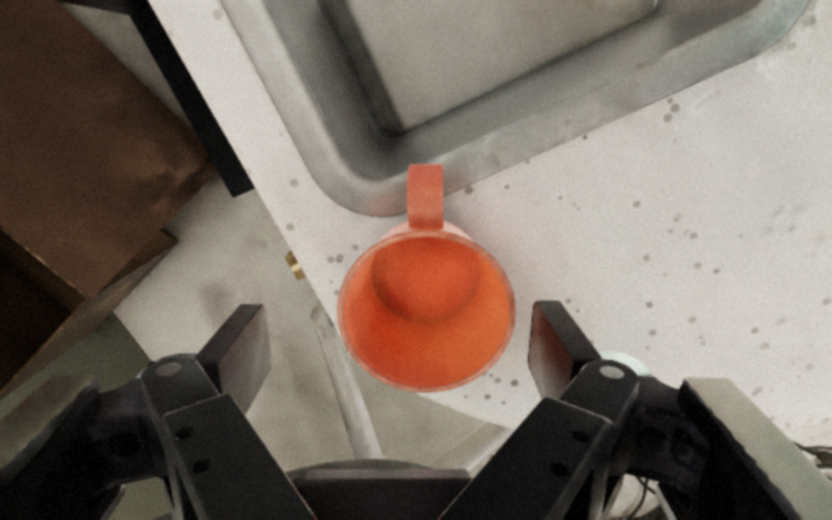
Query: Compute the left/right, up/down and forward/back components of the move to pixel (x=265, y=24), in the hand frame. Spell it out.
Result: Left forty-six millimetres, up ninety-one millimetres and forward forty-two millimetres.
Query: so is pixel (x=326, y=9) left of the tool tip or what
Reply YES or NO.
Result: YES.
Query: What tool-frame translation puts the tip on pixel (x=411, y=139)? Spell it out.
Result: Right three millimetres, up forty-eight millimetres and forward ninety millimetres.
Query: Vertically, in the gripper's view, how far is pixel (x=326, y=9) from the jaws' center line? Spell it out.
Result: Up one hundred four millimetres.
Query: What distance is pixel (x=326, y=9) from the camera at? Spell it out.
Result: Two hundred thirty-two millimetres.
